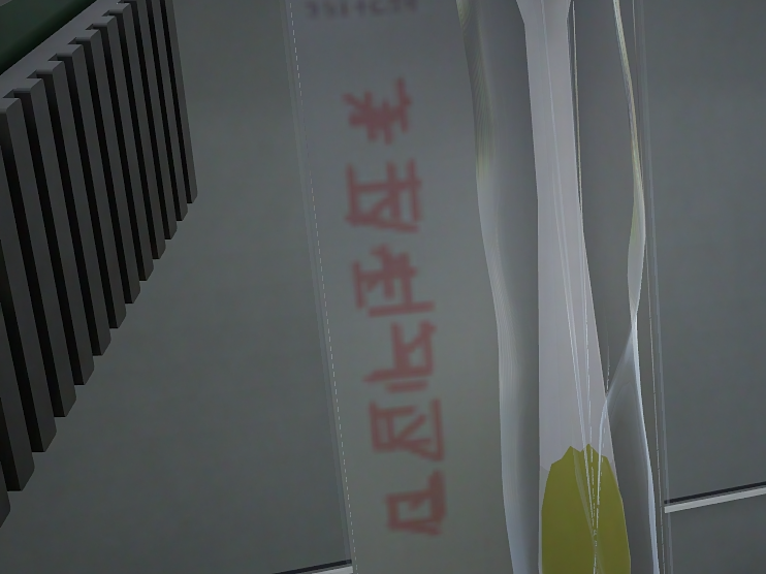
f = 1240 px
Question: What's the vertical misalignment between the gripper heading and pixel <487, 301>, seen in the wrist cam? (Unit: cm)
Answer: Down: 4 cm.

Question: Within 2 cm, is the end effector aimed at pixel <401, 355>? True or false?
Answer: False.

Question: How far into the scene is pixel <487, 301>, counting from the camera? (Unit: cm)
Answer: 16 cm.

Question: tell me up or down in the wrist image to point at pixel <480, 310>
Answer: Down.

Question: Suppose you drive the end effector forward by 5 cm. Would you still come up short of pixel <401, 355>? True or false?
Answer: False.

